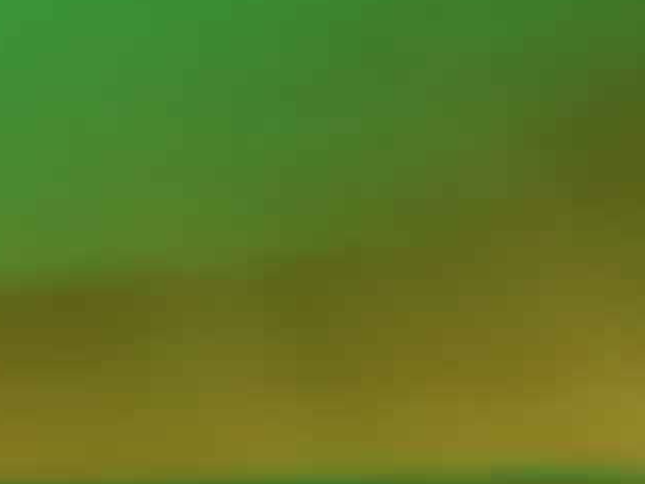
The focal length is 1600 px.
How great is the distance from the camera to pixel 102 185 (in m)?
0.114

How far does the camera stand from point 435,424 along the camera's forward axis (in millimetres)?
165

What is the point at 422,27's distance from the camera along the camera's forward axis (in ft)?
0.336

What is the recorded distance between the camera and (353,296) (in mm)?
136

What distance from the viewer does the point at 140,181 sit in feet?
0.376

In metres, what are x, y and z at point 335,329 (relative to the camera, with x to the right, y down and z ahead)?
(0.001, 0.008, 0.141)

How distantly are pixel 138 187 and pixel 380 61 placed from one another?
21 millimetres

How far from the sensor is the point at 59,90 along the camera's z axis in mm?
104

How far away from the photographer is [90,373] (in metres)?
0.142

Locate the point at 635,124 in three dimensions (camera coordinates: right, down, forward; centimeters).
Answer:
(2.3, -0.9, 11.7)

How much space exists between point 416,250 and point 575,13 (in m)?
0.032

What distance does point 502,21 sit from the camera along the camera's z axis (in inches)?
4.06

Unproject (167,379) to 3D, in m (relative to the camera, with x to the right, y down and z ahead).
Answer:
(-0.014, 0.013, 0.146)

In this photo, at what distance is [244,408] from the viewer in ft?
0.506
